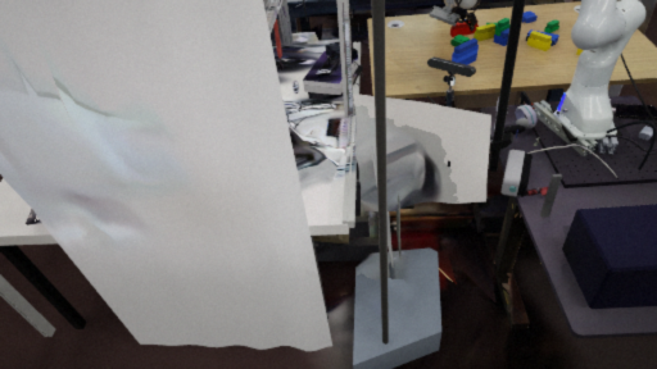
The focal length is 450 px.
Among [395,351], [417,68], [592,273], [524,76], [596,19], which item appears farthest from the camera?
[417,68]

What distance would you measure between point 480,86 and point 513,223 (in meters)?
0.57

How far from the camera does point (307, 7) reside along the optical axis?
8.237 feet

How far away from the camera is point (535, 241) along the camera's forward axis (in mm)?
1313

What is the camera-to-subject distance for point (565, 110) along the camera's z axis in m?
1.58

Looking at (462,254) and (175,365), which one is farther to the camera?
(462,254)

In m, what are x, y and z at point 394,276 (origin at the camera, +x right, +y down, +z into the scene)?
(0.284, 0.394, 1.926)

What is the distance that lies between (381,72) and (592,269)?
72.6 centimetres

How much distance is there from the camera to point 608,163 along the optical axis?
4.899 ft

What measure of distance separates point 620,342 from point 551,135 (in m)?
0.89

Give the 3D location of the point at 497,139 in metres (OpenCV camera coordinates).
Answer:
(0.562, -0.152, 1.496)

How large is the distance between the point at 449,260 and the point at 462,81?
839 millimetres

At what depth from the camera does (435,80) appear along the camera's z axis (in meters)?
1.91

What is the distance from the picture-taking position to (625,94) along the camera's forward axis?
2953mm

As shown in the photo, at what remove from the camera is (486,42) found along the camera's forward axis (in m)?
2.10

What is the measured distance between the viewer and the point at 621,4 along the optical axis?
1.38 meters

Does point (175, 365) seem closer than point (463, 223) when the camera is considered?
Yes
